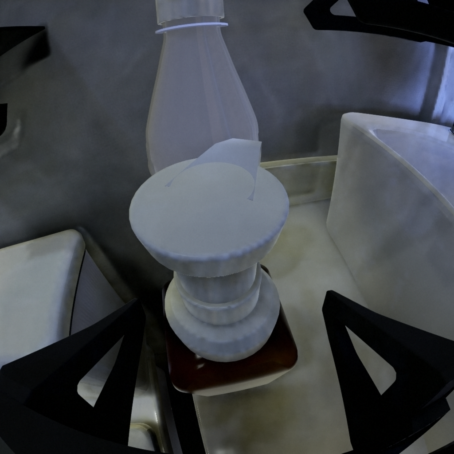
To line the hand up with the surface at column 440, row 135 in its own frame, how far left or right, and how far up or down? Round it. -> Right: 26 centimeters, up: 11 centimeters
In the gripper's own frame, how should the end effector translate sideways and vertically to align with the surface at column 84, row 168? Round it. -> Left: 15 centimeters, up: 5 centimeters
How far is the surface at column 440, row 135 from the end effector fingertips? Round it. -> Around 31 centimeters
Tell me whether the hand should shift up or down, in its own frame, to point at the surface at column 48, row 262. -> Down
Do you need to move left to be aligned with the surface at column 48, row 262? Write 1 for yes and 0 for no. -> 1
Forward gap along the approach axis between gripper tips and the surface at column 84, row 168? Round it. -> Around 13 centimeters
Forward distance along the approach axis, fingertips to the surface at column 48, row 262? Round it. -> Around 9 centimeters
